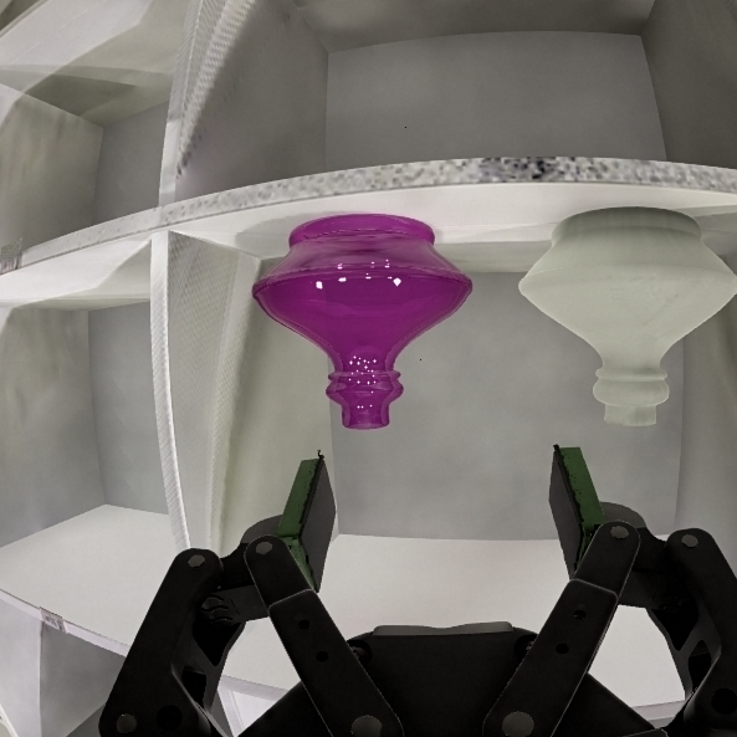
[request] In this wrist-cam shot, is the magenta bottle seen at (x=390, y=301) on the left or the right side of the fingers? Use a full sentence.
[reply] In the photo, the magenta bottle seen at (x=390, y=301) is found to the left of the gripper.
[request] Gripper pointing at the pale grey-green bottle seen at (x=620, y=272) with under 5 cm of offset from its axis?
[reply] no
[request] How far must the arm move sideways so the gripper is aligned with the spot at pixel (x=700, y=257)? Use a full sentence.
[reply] Compared with the fingertips, the spot at pixel (x=700, y=257) sits off to the side by 13.9 cm to the right.
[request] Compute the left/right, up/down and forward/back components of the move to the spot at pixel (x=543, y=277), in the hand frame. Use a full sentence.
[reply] In the tool frame, the spot at pixel (x=543, y=277) is offset from the fingertips by 5.9 cm to the right, 3.5 cm up and 11.9 cm forward.
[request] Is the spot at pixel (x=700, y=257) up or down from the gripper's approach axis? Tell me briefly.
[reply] Go up.
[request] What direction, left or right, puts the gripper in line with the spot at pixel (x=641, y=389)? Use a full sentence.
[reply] From the hand's current position, the spot at pixel (x=641, y=389) is to the right.
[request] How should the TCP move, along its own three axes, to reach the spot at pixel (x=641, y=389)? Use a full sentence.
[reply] The gripper should go 12.3 cm to the right, 2.5 cm down and 10.1 cm forward.
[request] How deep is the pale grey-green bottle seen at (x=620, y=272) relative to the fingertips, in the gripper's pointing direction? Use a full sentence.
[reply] The forward distance from the fingertips along the gripper's pointing direction to the pale grey-green bottle seen at (x=620, y=272) is 8.9 cm.
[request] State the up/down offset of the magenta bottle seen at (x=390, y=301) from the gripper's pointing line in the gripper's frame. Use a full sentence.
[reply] For the arm to point straight at the magenta bottle seen at (x=390, y=301), its up/down shift in the gripper's own frame is 2.2 cm up.
